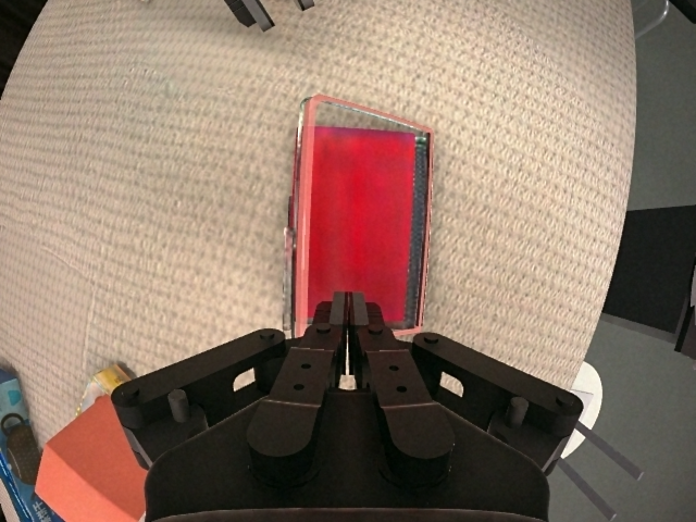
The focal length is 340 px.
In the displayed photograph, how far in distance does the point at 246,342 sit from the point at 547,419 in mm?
90

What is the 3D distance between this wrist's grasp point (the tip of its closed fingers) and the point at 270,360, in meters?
0.055

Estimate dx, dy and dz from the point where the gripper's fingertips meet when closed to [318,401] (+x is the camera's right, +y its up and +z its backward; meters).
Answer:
(-0.007, -0.005, 0.083)

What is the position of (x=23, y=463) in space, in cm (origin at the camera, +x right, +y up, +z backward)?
(-33.4, -20.9, -18.8)

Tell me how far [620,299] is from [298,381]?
0.417 meters

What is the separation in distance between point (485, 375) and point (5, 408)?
0.398 m

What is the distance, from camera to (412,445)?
0.175 feet

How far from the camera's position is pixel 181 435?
0.224ft

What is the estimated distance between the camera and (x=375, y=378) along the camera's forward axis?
0.255 ft

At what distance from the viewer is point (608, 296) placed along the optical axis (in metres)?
0.339

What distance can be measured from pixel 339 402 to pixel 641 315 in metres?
0.382

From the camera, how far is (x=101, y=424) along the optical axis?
163mm

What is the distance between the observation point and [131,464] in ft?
0.510

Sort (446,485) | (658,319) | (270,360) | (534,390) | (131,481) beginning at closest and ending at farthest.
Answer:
(446,485)
(534,390)
(270,360)
(131,481)
(658,319)

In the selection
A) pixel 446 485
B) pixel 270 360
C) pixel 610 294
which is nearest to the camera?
pixel 446 485

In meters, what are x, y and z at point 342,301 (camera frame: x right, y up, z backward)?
(-0.002, -0.017, -0.140)

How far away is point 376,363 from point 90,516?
217 mm

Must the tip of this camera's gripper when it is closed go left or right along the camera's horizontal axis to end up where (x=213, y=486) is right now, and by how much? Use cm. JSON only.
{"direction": "left", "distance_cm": 2.5}

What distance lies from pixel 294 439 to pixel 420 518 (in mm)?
35

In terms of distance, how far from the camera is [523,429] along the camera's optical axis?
7.3 centimetres

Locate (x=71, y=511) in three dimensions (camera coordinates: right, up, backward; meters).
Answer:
(-0.181, -0.164, -0.125)

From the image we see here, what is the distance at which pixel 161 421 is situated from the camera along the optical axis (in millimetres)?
72

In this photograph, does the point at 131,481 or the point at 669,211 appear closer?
the point at 131,481

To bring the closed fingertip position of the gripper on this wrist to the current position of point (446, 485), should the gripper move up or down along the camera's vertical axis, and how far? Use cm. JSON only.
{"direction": "down", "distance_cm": 1.7}

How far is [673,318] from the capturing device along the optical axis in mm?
226

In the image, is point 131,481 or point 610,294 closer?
point 131,481

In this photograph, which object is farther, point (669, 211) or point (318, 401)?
point (669, 211)
